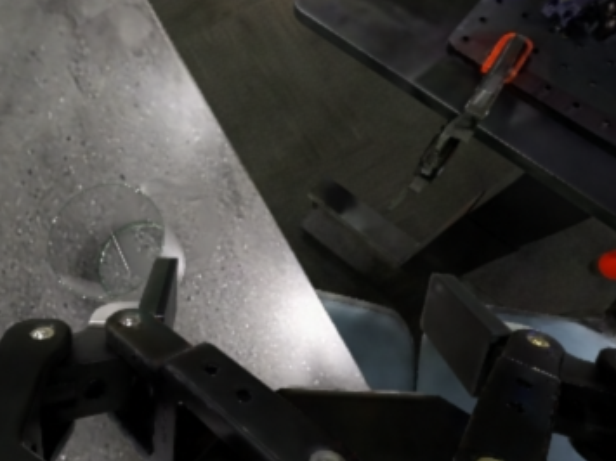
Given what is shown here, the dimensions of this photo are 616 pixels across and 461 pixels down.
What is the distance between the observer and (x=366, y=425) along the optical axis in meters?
0.090

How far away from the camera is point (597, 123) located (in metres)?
0.404

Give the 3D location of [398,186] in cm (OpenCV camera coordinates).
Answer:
(25.7, -13.6, 146.9)

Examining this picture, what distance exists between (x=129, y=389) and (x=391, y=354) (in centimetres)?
66.1

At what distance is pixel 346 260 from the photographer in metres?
1.397

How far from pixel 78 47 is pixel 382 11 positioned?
29.7 centimetres

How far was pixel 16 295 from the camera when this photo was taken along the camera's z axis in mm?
368

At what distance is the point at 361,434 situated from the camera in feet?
0.287

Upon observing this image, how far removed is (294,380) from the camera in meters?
0.369

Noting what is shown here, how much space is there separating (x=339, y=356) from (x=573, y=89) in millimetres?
286

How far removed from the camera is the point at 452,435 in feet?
0.300

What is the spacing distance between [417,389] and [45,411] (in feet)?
2.257

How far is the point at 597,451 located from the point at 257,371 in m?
0.272

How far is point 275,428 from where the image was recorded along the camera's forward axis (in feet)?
0.249

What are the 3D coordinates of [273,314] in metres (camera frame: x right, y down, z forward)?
(-0.032, 0.068, 0.381)

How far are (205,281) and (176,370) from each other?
305 mm

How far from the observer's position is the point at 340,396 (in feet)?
0.317

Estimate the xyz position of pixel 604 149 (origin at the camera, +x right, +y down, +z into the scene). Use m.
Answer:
(0.228, -0.065, 0.409)
